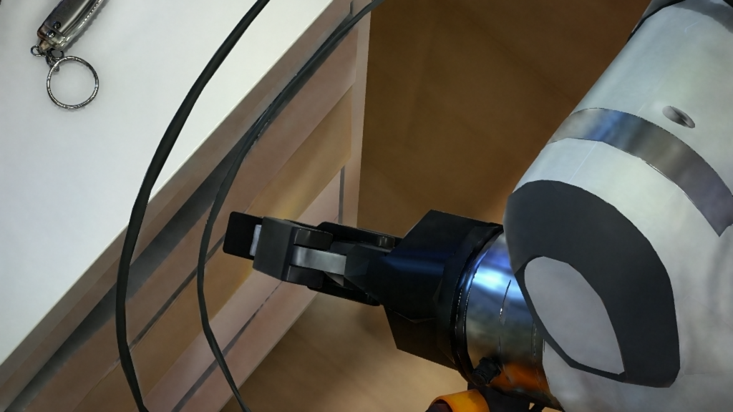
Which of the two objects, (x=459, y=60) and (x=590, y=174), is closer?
(x=590, y=174)

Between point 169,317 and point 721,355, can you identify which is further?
point 169,317

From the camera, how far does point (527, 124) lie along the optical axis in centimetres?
220.6

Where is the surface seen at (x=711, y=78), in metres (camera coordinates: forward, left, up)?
(1.254, -0.148, 0.055)

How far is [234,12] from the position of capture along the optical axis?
1.444 m

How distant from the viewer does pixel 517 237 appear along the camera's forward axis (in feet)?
4.101

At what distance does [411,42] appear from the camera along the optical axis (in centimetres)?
222.3

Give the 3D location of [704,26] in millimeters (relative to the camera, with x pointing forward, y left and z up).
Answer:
(1267, -146, 78)

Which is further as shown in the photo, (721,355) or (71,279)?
(71,279)

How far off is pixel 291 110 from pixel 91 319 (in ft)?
0.529

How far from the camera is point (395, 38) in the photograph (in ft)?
7.295

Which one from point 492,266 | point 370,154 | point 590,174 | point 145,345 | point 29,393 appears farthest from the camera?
point 370,154

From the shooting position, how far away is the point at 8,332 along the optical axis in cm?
139.4

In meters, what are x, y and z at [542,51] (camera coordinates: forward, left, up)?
(2.223, -0.133, 0.117)

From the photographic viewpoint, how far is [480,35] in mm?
2226

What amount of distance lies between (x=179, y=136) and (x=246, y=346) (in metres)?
0.611

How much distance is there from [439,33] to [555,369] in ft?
3.023

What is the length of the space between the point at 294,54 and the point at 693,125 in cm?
27.6

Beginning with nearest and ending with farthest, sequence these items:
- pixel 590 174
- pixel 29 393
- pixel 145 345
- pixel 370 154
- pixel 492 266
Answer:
1. pixel 590 174
2. pixel 492 266
3. pixel 29 393
4. pixel 145 345
5. pixel 370 154

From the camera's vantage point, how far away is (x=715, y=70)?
125.6 centimetres

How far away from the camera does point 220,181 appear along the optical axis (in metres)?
1.597

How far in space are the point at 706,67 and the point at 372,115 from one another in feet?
3.147

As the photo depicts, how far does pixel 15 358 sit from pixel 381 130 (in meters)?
0.828
